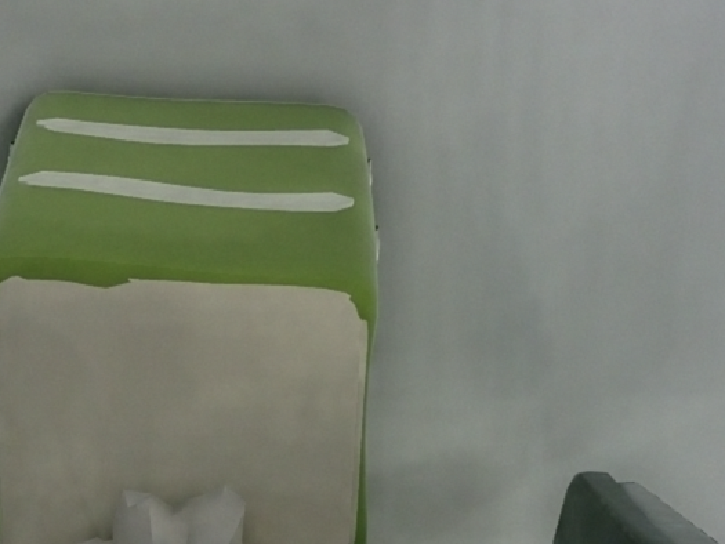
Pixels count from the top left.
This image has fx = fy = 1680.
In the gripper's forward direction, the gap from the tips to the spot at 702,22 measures 1.0 in.
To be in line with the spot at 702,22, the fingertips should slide 1.8 in right.
